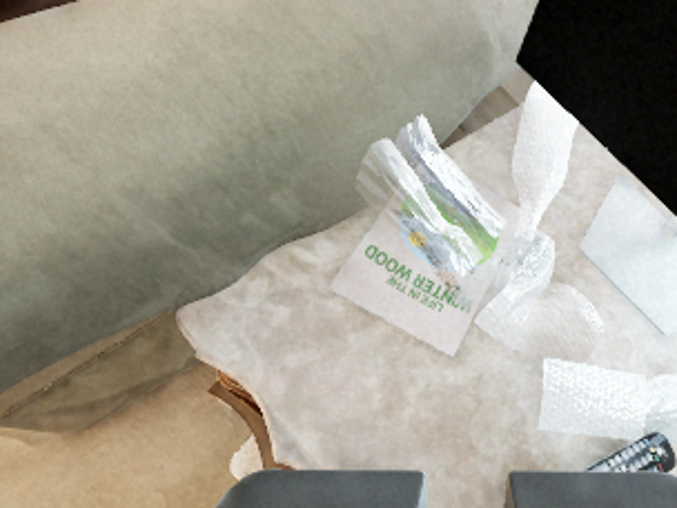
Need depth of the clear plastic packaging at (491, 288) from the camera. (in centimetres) About 42.3 centimetres from the camera.
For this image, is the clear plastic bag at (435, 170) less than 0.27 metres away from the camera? no
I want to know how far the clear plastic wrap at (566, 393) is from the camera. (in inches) It's 16.8 inches away.
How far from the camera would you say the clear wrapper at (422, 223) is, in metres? 0.472 metres.
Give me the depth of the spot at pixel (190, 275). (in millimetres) Close to 463 millimetres.
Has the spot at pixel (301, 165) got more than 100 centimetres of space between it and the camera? no
